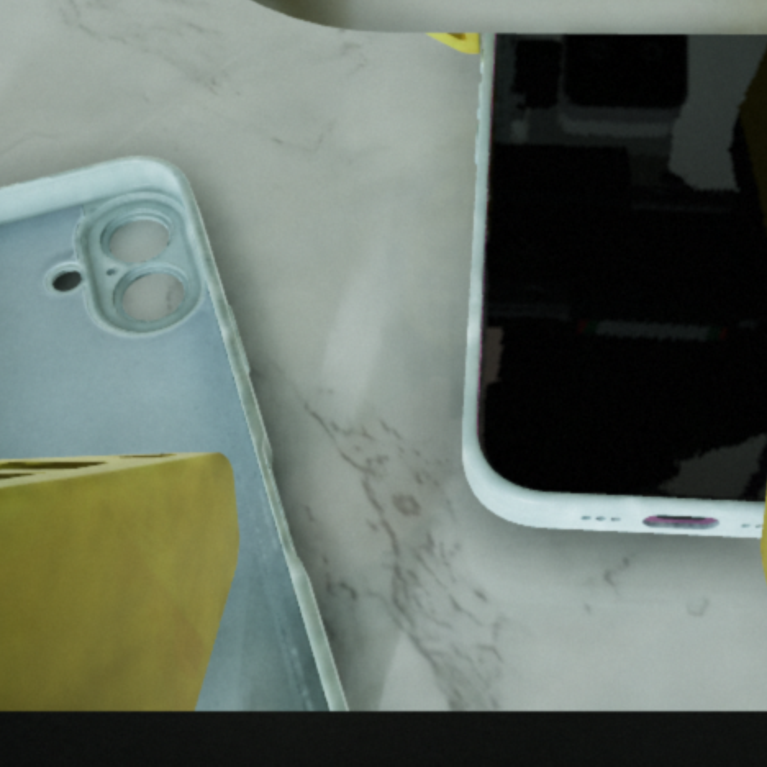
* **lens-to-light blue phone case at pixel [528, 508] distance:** 15 centimetres
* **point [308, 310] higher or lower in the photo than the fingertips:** higher
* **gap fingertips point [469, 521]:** 6 centimetres
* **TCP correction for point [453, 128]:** left by 1 centimetre, up by 4 centimetres
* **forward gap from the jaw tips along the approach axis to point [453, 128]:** 14 centimetres
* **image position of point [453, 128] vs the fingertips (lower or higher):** higher
